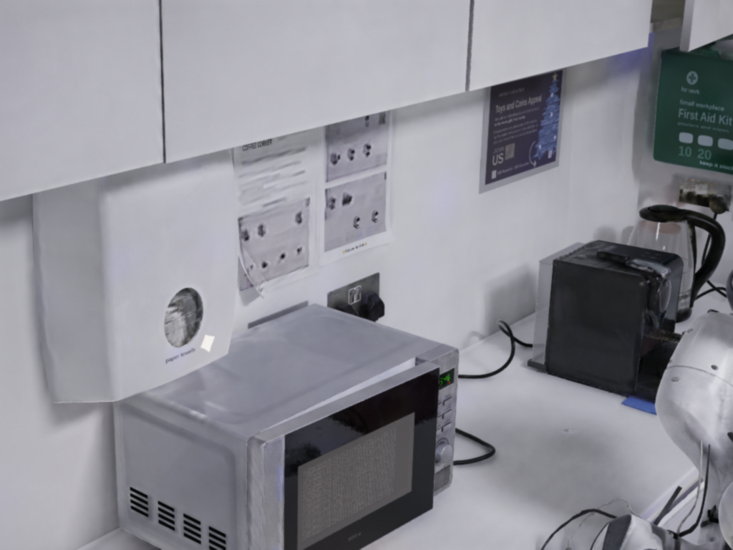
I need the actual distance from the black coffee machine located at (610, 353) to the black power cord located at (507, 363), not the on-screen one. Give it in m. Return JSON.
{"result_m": 0.20}
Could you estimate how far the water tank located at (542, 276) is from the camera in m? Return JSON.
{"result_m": 2.35}
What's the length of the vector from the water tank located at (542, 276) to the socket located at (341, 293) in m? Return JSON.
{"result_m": 0.45}
